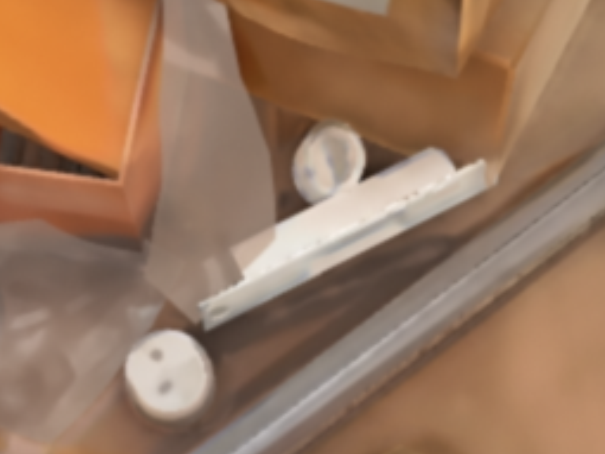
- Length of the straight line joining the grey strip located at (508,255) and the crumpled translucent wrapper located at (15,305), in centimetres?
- Somewhere around 20 cm.
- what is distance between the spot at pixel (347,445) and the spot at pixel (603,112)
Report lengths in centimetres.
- The distance is about 18 cm.
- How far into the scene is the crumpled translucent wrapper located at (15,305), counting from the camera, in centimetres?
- Roughly 64 cm from the viewpoint.
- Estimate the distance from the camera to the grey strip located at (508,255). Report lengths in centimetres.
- Roughly 66 cm.
